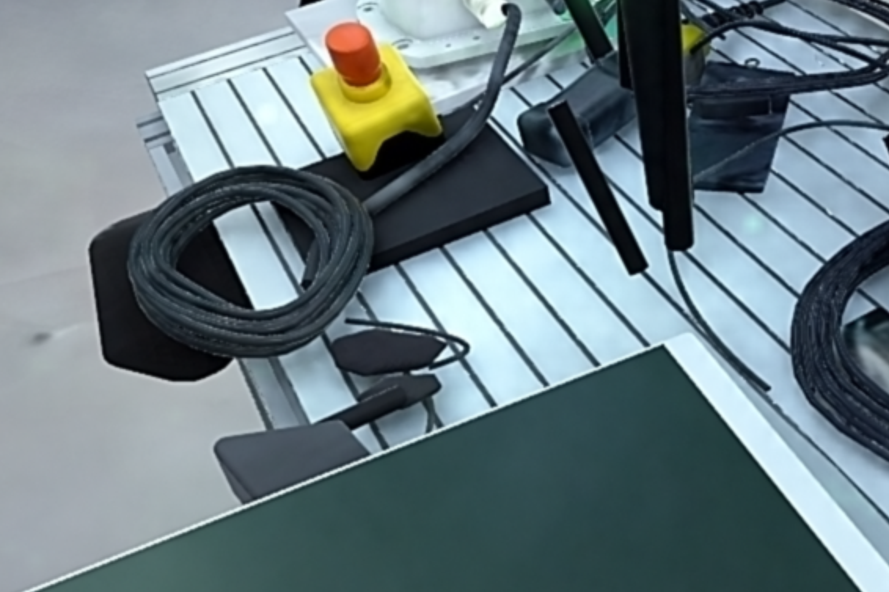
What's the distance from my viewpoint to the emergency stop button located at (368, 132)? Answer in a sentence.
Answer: Looking through the camera, the emergency stop button located at (368, 132) is about 0.755m away.
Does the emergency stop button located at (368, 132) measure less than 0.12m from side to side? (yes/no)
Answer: yes
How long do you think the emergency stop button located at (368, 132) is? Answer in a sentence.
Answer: End to end, the emergency stop button located at (368, 132) spans about 0.099m.
